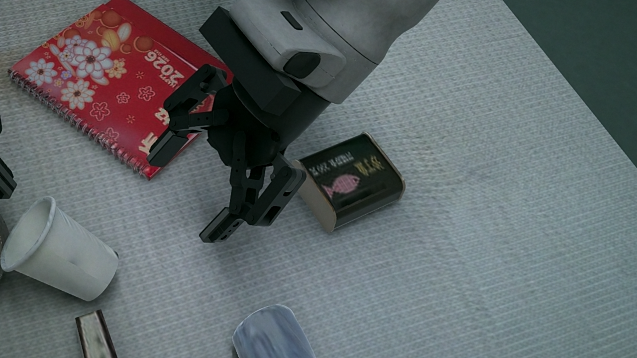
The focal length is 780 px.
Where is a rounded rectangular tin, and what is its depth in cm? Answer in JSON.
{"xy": [365, 183], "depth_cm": 81.5}
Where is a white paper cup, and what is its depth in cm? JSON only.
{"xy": [58, 238], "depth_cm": 67.2}
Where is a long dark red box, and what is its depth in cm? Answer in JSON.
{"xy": [94, 344], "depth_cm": 68.1}
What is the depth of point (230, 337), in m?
0.738
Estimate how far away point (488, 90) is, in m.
0.980
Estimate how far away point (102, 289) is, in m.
0.708
